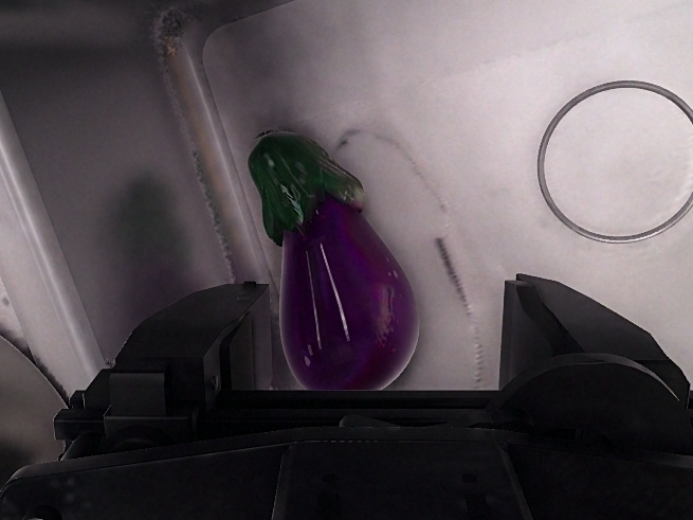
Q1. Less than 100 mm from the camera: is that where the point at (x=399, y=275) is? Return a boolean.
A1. False

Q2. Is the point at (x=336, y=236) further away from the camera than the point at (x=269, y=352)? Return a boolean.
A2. True

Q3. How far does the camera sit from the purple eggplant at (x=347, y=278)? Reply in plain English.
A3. Measured from the camera, the purple eggplant at (x=347, y=278) is 196 mm away.

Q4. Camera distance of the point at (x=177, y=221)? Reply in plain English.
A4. The point at (x=177, y=221) is at a depth of 196 mm.

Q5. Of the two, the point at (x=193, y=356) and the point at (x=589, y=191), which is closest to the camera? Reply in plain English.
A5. Of the point at (x=193, y=356) and the point at (x=589, y=191), the one in front from the camera's view is the point at (x=193, y=356).

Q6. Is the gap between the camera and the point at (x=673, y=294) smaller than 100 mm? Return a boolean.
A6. False

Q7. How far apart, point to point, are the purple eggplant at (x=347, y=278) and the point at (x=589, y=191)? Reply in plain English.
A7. distance from the purple eggplant at (x=347, y=278) to the point at (x=589, y=191) is roughly 65 mm

